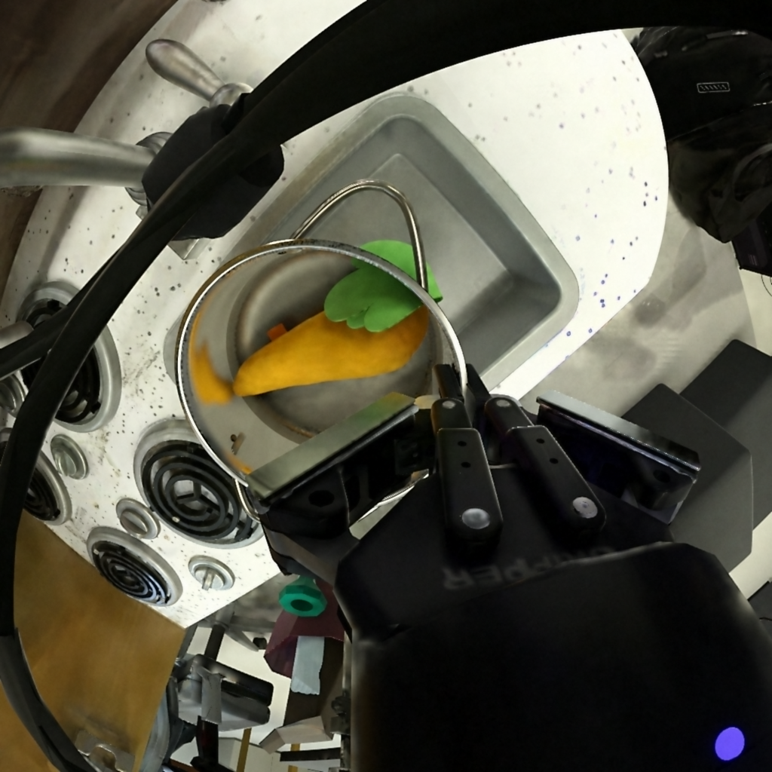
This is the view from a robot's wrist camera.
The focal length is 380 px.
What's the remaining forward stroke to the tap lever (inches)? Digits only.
0.7
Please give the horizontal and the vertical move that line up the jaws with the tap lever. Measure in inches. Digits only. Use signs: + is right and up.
[-5.4, +6.8]
